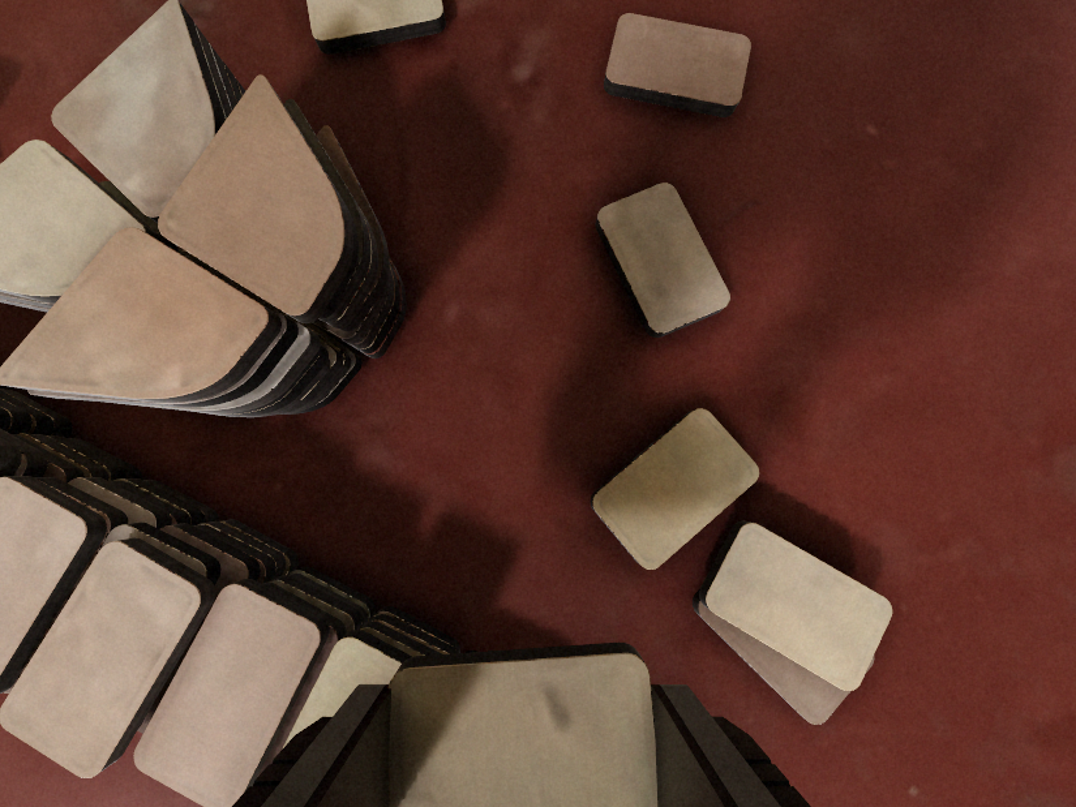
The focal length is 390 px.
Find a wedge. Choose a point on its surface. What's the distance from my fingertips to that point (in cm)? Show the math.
Where the fingertips would meet: at (522, 751), depth ≈ 7.0 cm
Wedge: at (111, 123), depth ≈ 9.6 cm
Ahead = object depth − fingertip depth = 9.6 − 7.0 = 2.6 cm
Right of the fingertips ≈ -10.1 cm
Down from the fingertips ≈ -13.3 cm
Distance = √(ahead² + right² + down²) = √(2.6² + (-10.1)² + (-13.3)²) = 16.9 cm
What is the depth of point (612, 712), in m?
0.07
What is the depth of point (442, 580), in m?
0.12
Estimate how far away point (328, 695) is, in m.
0.10
